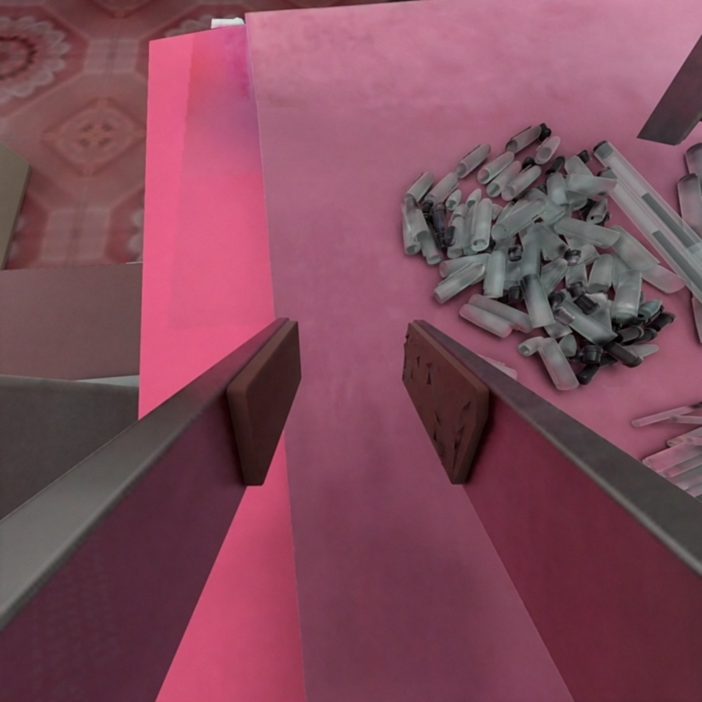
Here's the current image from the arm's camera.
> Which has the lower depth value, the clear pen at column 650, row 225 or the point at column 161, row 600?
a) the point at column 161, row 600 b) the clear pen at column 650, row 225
a
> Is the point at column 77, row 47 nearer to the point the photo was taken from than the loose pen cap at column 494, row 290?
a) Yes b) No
b
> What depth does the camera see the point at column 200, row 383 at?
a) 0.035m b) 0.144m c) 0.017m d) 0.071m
a
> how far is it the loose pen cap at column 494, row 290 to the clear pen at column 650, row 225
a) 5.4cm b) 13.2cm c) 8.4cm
b
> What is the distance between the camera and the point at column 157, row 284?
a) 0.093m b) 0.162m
b
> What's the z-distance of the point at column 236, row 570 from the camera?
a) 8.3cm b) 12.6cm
b
